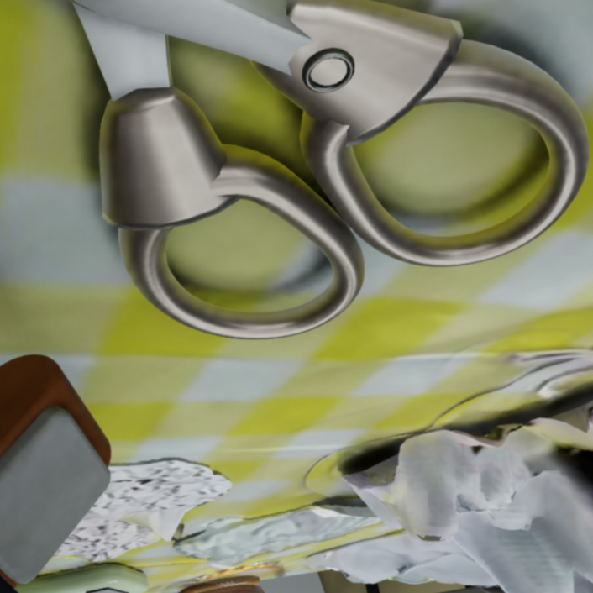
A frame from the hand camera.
1. Along the optical axis, what's the offset from point [382, 318] to the phone at [87, 585]?
223 mm.
2. How far does the camera sit from point [568, 273]?
180 mm.
3. Depth estimate for point [197, 226], please.
129 mm.
4. How much farther away does point [466, 396] sit than point [280, 233]?
118 mm.
5. what depth is point [290, 461] at
288 mm.
6. Depth of point [542, 553] from the viewer?
300 mm.
7. What's the spatial distance between point [568, 273] and the phone at [87, 585]?
337 mm.
